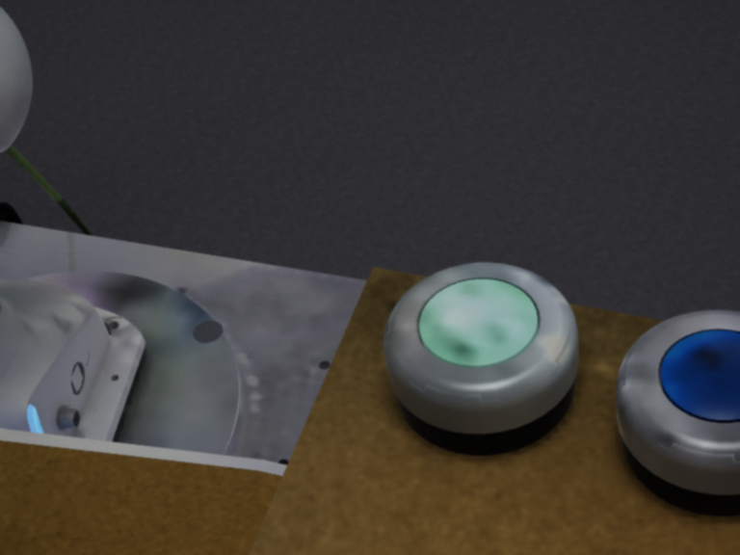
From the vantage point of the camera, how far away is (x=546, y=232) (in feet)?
7.928

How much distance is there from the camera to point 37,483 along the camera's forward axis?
864 millimetres

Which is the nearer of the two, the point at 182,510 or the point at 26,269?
the point at 182,510

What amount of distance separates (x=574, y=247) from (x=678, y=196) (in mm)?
197

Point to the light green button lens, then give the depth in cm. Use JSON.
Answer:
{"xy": [488, 308], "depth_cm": 56.9}

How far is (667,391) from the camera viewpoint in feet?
1.751

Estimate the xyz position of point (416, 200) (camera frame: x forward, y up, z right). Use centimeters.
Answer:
(250.7, 12.5, 7.6)

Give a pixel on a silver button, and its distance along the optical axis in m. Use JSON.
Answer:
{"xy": [667, 464], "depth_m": 0.526}

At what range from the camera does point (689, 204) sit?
7.942 feet

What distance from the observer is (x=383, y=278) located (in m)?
0.643

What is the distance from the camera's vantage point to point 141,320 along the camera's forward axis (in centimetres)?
121.4

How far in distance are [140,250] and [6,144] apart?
420 millimetres

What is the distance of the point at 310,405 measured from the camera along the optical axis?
1.149m

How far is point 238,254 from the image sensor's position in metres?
2.469

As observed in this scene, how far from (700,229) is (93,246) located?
1309 mm

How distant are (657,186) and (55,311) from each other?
5.039 feet

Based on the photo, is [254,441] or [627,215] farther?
[627,215]

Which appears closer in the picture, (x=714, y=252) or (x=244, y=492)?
(x=244, y=492)

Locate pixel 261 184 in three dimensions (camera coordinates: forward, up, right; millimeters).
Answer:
(2584, 156, -182)
